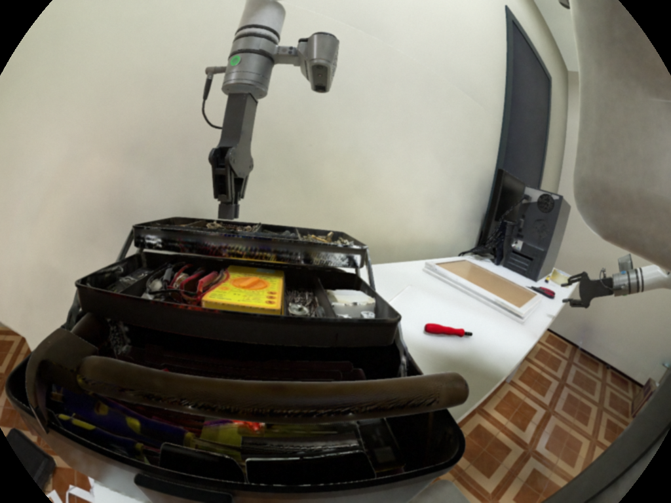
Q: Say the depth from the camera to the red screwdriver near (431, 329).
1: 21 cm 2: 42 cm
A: 2
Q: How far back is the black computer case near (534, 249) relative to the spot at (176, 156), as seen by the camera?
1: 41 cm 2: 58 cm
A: 1
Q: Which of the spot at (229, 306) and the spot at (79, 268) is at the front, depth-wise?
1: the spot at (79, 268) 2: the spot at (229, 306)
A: 2
